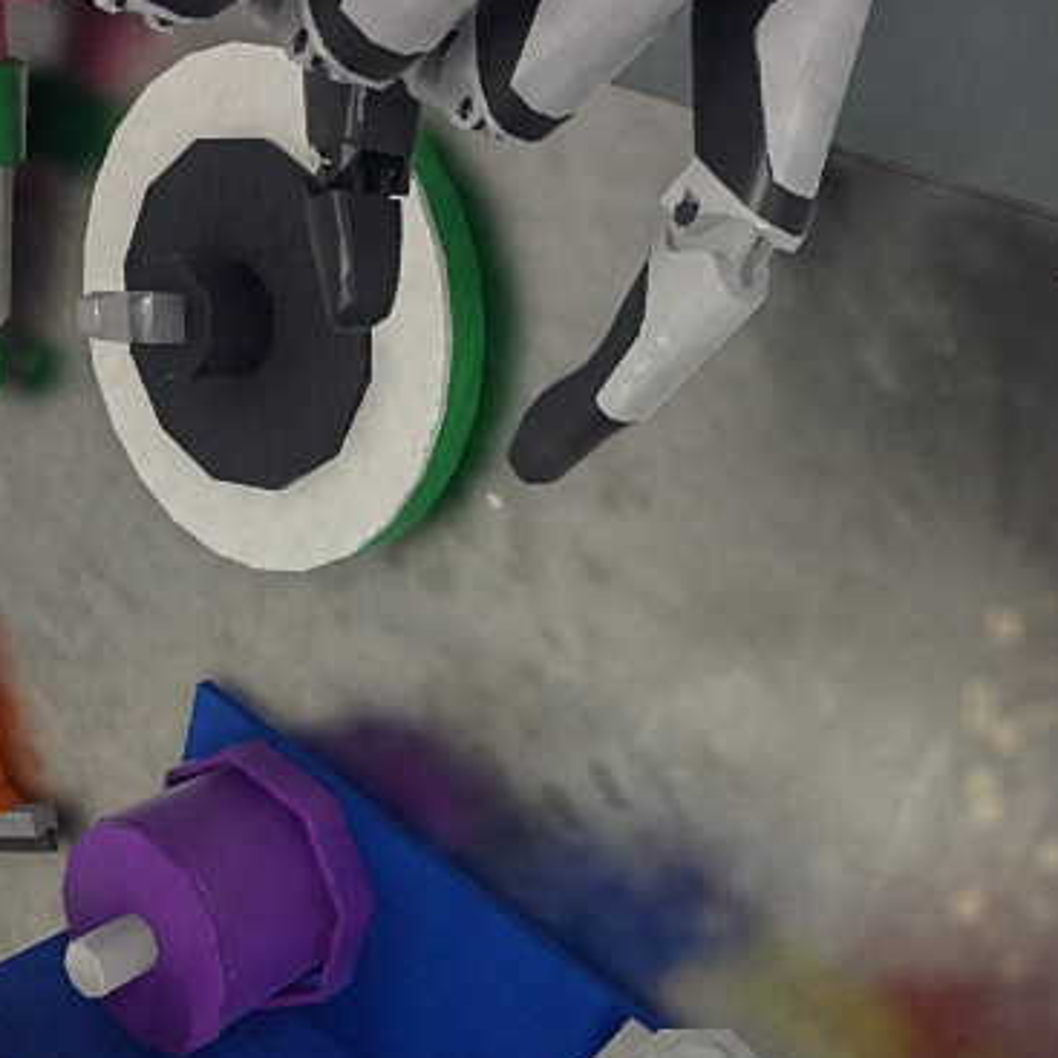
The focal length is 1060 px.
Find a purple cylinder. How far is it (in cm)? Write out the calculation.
Pixel: (139, 892)
Edges: (83, 833), (197, 1048)
Size in pixels = sqrt((197 - 83)^2 + (1048 - 833)^2) = 243 px
Physical size: about 7.0 cm
Distance = focal length * physical size / size in pixels = 1060 * 7.0 / 243 = 30.5 cm
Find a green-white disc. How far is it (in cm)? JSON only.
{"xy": [275, 529], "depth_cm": 30.1}
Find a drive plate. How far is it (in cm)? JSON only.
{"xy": [206, 304], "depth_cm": 26.3}
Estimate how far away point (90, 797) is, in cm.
40.2
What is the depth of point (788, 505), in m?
0.243
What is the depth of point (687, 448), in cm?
25.2
